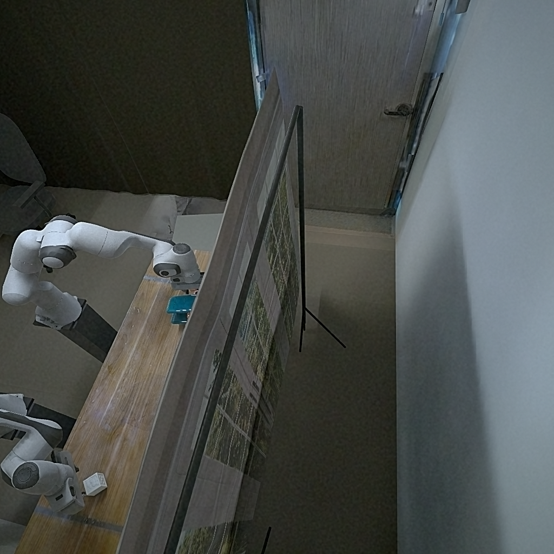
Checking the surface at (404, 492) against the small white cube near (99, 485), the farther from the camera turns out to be the surface at (404, 492).
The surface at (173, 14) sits 6.9 ft from the camera.
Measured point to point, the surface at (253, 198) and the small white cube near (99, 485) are 3.9 ft apart.
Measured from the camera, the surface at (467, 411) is 4.2 ft away.
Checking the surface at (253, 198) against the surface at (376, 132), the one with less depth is the surface at (253, 198).
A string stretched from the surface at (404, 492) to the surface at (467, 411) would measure 2.9 ft.
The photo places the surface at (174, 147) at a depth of 9.6 ft.
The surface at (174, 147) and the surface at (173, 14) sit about 3.3 ft from each other.
